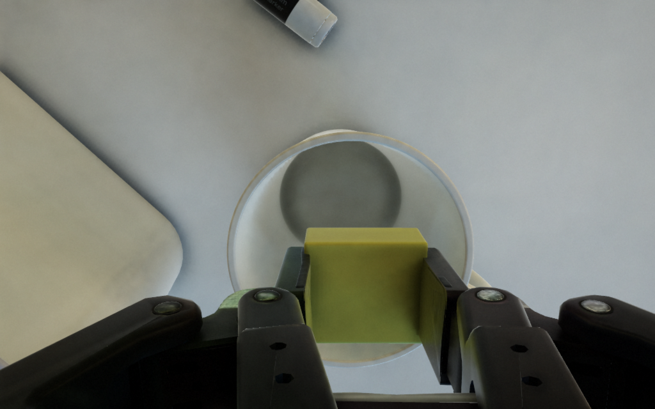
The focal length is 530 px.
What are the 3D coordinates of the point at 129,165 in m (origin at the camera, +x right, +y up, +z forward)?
(-0.103, 0.021, 0.274)

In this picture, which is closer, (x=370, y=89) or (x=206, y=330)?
(x=206, y=330)

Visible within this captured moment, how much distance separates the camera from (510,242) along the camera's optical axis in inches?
11.26

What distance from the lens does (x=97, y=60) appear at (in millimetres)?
263

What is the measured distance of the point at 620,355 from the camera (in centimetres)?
9.0

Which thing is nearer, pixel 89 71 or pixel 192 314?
pixel 192 314

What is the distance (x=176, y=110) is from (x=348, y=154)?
0.298 feet

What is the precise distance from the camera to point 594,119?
0.27 metres

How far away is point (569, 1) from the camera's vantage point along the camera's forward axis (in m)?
0.26

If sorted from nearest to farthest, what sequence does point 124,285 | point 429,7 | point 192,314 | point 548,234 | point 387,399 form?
point 387,399
point 192,314
point 124,285
point 429,7
point 548,234

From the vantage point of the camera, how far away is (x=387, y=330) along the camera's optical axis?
0.14 meters

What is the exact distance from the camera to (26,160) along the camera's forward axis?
211 mm

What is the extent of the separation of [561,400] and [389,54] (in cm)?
22.5

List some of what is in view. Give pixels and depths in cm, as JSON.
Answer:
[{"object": "yellow block", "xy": [374, 261], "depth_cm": 13.6}]

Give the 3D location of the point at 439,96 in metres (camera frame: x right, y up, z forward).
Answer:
(0.057, 0.055, 0.269)

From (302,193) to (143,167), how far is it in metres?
0.08

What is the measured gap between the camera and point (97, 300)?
0.574 feet

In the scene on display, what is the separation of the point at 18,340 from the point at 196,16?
17.8cm
